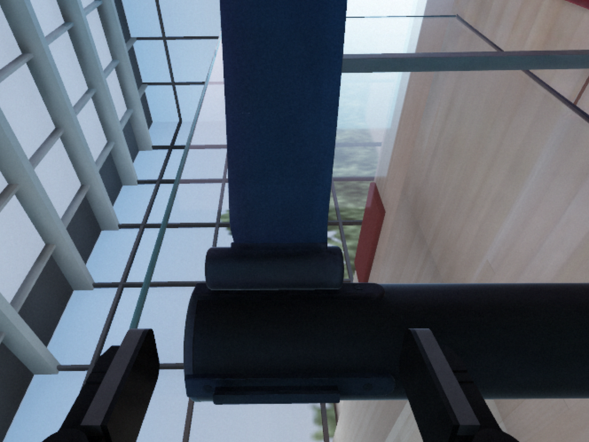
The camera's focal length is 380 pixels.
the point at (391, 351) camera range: 0.181m.
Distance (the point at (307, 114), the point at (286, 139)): 0.014m.
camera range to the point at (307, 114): 0.161m.
